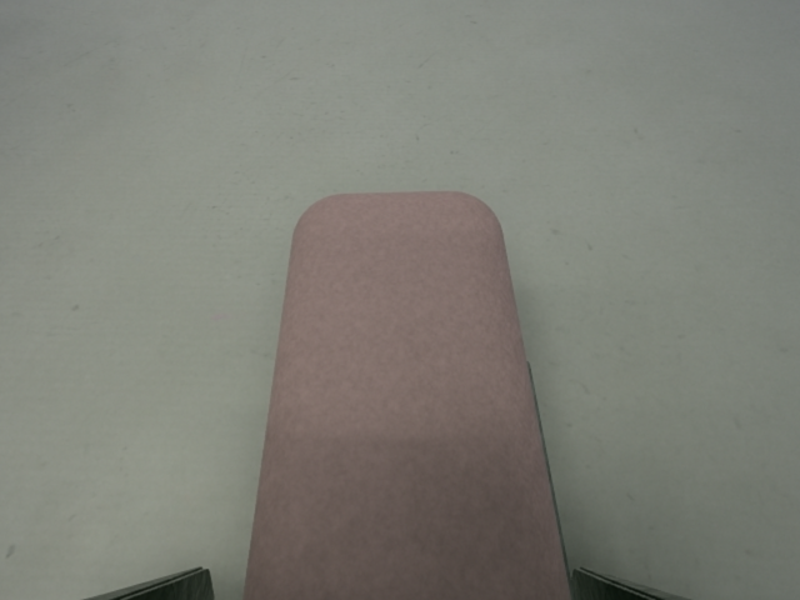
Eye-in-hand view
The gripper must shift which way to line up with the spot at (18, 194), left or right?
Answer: Left.
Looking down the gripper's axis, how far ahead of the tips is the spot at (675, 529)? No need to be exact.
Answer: About 2 centimetres.
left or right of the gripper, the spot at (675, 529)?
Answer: Right.
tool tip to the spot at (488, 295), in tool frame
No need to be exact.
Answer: 3 centimetres to the right; 6 centimetres up; 2 centimetres forward.
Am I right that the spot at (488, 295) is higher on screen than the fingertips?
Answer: Yes.
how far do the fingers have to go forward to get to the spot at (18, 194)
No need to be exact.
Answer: About 13 centimetres.
